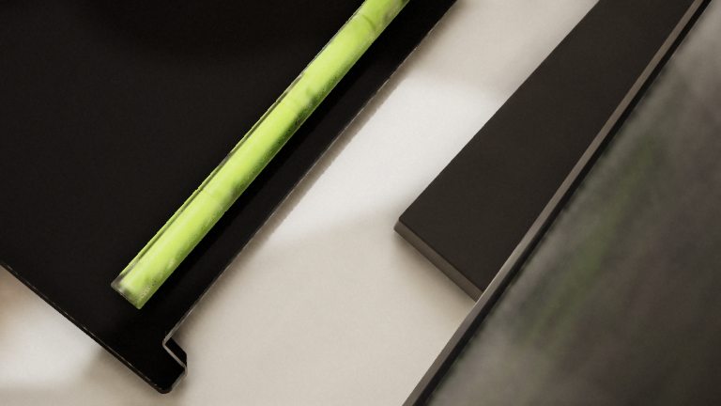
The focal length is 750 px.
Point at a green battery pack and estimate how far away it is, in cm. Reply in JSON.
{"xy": [293, 105], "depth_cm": 40.6}
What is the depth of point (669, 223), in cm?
16.8
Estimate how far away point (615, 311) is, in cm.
15.9
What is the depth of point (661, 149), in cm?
21.4
